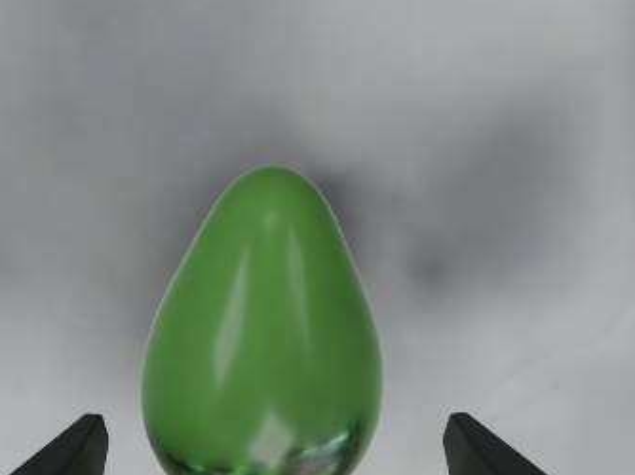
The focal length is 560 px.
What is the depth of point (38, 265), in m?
0.152
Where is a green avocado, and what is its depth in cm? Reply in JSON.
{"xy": [301, 341], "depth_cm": 10.4}
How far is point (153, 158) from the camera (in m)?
0.135
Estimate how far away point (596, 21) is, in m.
0.114
